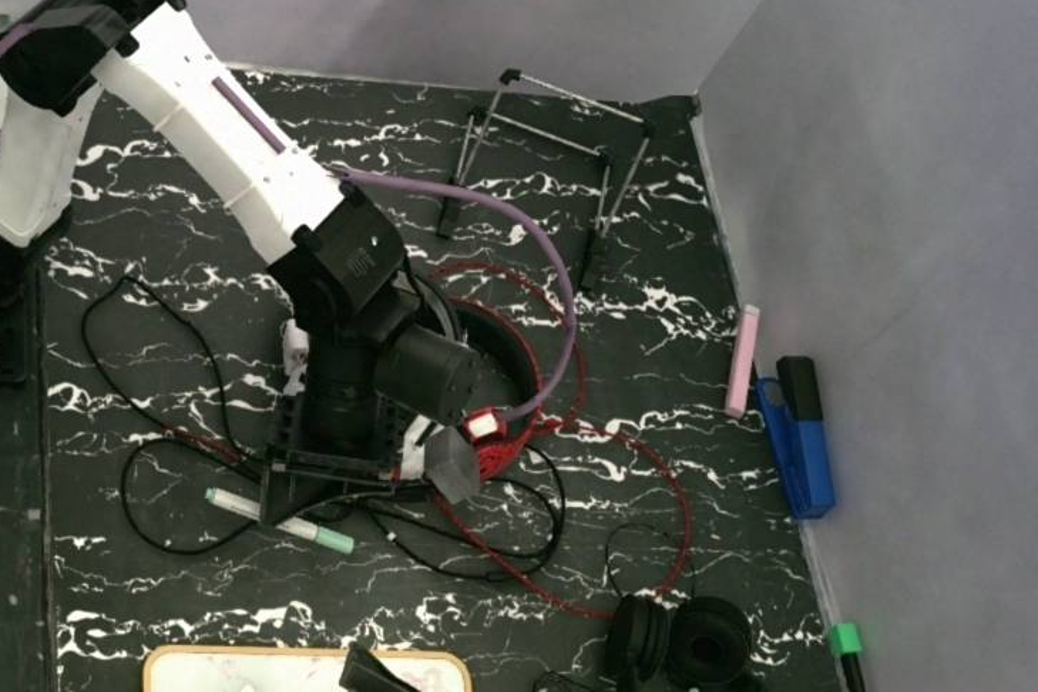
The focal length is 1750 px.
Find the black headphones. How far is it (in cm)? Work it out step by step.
Location: (715, 638)
Edge pixels: (606, 642), (752, 642)
Apparent size = 752 - 606 = 146 px
Real size: about 12.3 cm
Depth = focal length * real size / apparent size = 1750 * 12.3 / 146 = 147.4 cm
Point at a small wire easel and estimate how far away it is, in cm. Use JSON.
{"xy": [591, 255], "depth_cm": 171.6}
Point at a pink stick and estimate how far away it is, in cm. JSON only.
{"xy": [732, 402], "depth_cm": 167.3}
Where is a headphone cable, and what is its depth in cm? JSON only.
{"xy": [168, 550], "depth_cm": 145.2}
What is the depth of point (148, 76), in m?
1.15
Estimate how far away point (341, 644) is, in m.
1.46
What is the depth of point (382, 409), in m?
1.32
